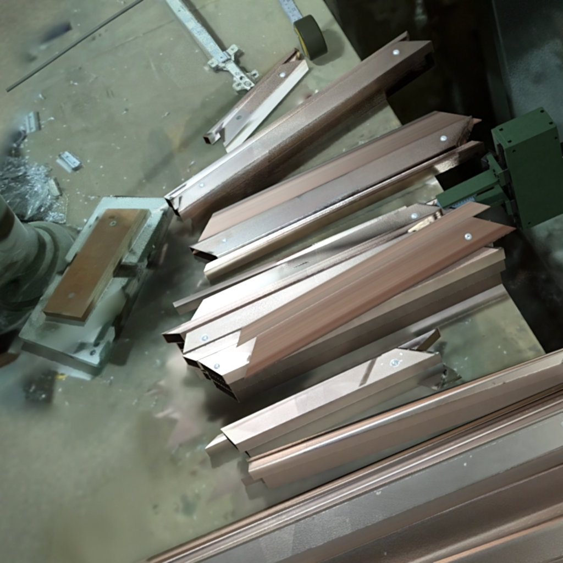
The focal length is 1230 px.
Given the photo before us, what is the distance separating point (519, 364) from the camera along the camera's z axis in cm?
142.2

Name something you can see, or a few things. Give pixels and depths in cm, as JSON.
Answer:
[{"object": "brown rectangular block", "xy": [74, 299], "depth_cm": 167.1}, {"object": "brown metal profile", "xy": [361, 157], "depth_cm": 169.7}]

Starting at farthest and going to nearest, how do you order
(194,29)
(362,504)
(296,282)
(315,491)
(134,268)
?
(194,29) > (134,268) > (296,282) > (315,491) > (362,504)

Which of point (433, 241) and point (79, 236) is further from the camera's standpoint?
point (79, 236)

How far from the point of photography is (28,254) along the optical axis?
5.583 ft

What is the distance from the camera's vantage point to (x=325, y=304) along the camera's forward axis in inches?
58.46

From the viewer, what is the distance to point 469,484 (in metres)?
1.32

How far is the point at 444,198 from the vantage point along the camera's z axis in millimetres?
1575

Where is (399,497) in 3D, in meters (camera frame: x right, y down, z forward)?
(0.128, 0.233, 1.333)

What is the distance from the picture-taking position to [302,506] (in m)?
1.41

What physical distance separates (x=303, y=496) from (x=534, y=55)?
3.461 ft

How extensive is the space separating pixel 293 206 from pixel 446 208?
0.22m

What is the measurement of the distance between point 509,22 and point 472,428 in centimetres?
91.3

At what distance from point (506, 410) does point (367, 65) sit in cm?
58.0

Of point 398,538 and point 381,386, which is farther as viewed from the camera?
point 381,386

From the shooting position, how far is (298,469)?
4.753ft

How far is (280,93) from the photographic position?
1812mm

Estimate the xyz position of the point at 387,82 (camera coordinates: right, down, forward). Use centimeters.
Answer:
(15.1, -28.2, 174.9)
